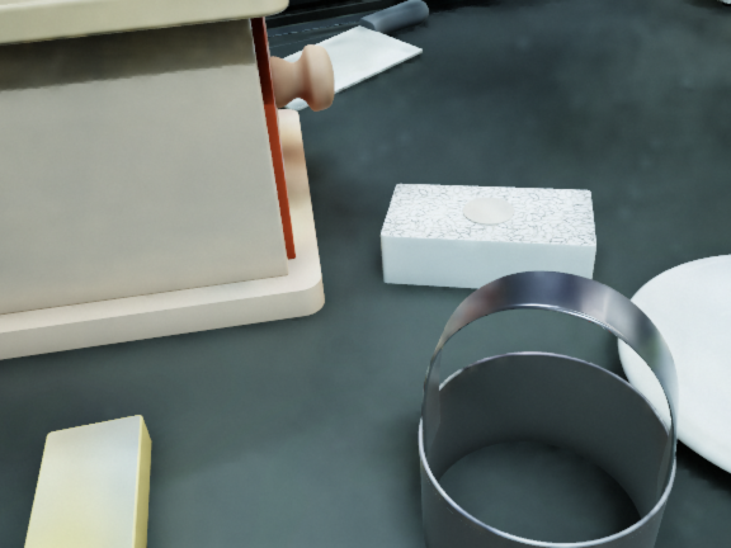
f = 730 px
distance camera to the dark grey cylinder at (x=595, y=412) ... 18 cm
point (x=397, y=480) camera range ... 19 cm
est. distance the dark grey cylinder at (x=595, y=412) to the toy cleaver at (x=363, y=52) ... 31 cm
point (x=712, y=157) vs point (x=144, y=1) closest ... point (x=144, y=1)
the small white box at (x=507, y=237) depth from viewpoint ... 24 cm
